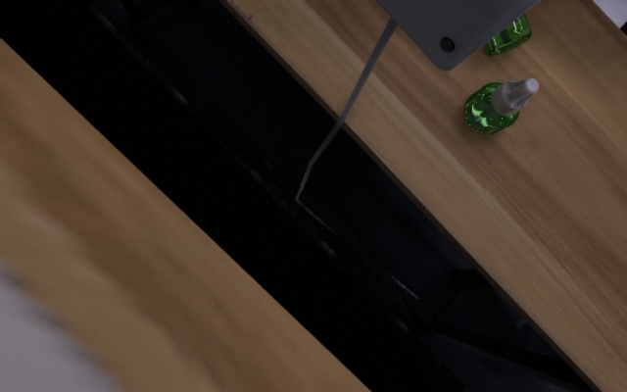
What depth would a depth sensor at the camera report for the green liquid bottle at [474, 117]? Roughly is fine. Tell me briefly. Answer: 45cm from the camera.
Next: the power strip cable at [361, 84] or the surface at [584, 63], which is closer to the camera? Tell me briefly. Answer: The closer one is the power strip cable at [361, 84].
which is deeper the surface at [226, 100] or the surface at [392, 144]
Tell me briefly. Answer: The farther one is the surface at [226, 100].
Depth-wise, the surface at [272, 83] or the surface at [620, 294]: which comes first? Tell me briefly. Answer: Closer: the surface at [620, 294]
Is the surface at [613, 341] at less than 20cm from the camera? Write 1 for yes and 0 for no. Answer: 0
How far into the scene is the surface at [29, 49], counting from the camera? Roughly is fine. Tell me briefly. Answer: Around 108cm.
